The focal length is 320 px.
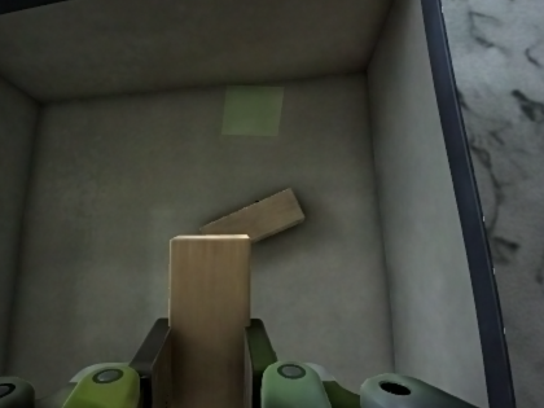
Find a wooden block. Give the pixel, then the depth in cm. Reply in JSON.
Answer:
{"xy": [255, 220], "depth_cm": 23.9}

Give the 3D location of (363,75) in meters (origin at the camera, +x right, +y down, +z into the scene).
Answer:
(0.072, -0.106, 0.280)

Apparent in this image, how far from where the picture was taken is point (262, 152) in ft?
0.878

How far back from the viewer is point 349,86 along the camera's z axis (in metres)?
0.278

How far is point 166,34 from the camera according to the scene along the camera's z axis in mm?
222

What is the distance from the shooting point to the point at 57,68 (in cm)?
23.9

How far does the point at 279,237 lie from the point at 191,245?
15.9cm

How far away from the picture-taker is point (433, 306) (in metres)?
0.181

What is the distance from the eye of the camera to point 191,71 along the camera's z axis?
262 millimetres

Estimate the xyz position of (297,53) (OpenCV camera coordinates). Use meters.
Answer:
(0.017, -0.115, 0.252)

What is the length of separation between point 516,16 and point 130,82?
1.045 feet

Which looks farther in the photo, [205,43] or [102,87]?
[102,87]

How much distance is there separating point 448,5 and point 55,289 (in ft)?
1.329

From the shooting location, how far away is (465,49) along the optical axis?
28.4cm

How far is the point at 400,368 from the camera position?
8.73 inches

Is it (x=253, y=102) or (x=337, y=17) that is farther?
(x=253, y=102)

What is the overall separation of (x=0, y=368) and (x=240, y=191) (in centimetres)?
24.2

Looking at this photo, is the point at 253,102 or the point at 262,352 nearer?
the point at 262,352
